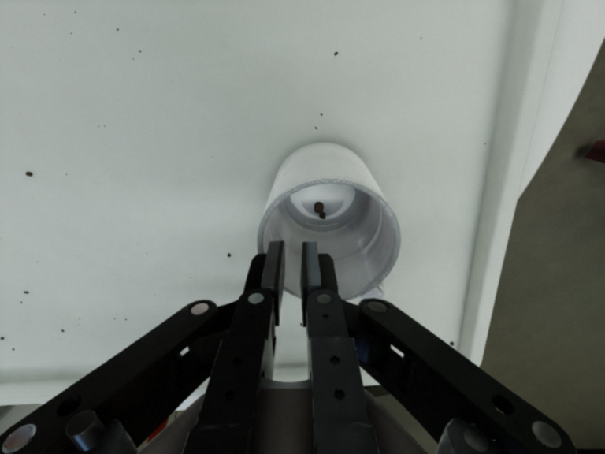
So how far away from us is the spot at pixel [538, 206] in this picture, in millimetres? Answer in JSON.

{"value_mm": 1021}

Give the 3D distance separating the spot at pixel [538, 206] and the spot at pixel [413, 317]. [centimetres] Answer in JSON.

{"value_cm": 99.4}

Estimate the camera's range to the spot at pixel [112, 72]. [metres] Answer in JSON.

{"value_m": 0.220}

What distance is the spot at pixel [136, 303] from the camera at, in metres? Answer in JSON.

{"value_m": 0.317}

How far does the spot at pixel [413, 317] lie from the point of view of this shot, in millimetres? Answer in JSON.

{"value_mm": 316}

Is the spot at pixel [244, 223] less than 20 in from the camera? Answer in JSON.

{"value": true}

